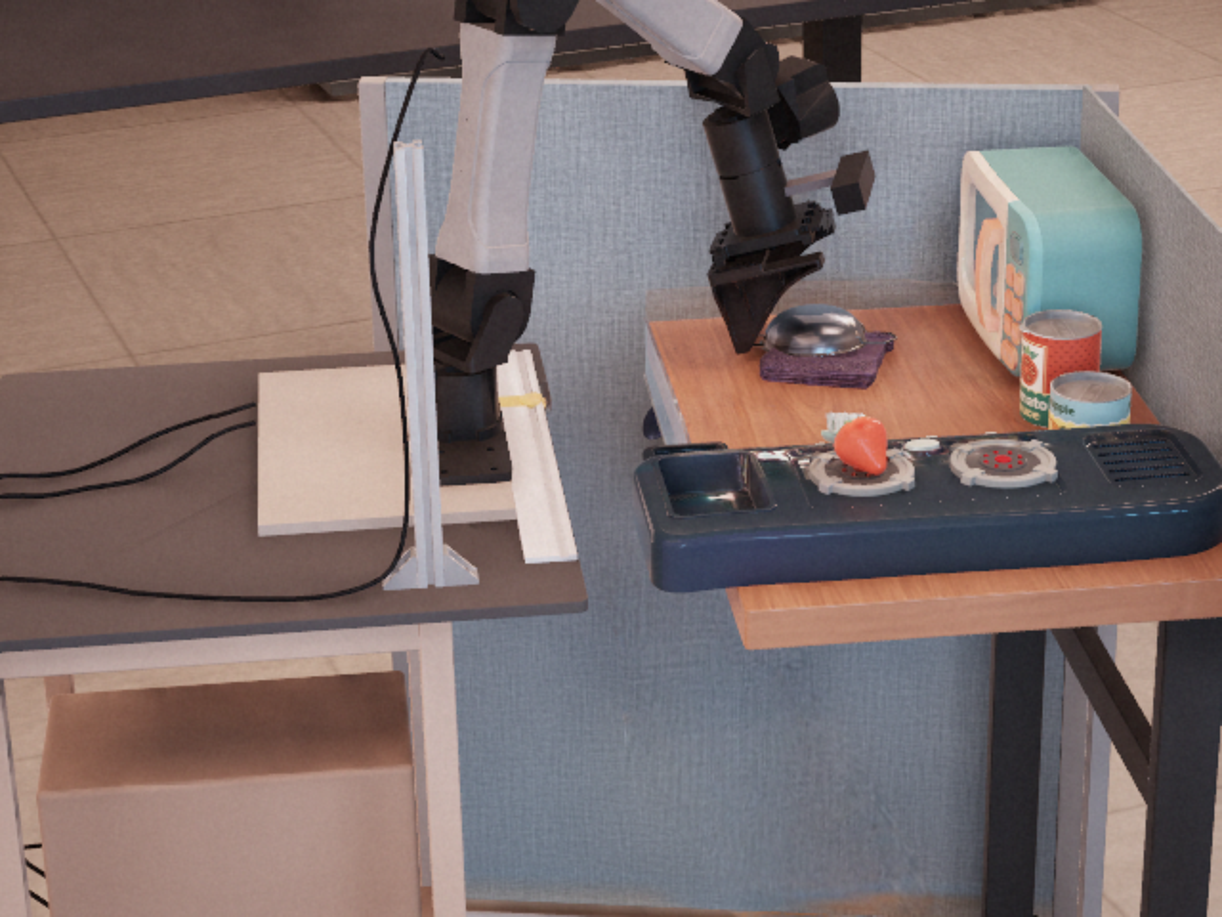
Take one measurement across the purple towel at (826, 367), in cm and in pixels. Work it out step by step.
Physical span ≈ 10.4 cm
Edges: (760, 371), (879, 365)
Span in the image = √((879 - 760)² + (371 - 365)²) = 119 px
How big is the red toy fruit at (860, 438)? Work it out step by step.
Physical span ≈ 4.0 cm
Edges: (860, 416), (860, 469)
Span in the image = 469 - 416 = 53 px
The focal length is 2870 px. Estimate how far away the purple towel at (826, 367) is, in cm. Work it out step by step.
Depth = focal length × physical span / span in the image = 2870 × 10.4 / 119 = 250.8 cm
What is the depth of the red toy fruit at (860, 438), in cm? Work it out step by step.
Depth = focal length × physical span / span in the image = 2870 × 4.0 / 53 = 216.6 cm
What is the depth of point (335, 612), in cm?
211.7
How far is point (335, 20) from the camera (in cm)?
358.2
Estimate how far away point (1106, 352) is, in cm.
245.8
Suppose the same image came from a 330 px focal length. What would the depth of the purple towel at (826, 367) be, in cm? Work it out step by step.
Depth = focal length × physical span / span in the image = 330 × 10.4 / 119 = 28.8 cm
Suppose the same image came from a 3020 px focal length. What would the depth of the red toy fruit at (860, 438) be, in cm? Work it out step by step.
Depth = focal length × physical span / span in the image = 3020 × 4.0 / 53 = 227.9 cm
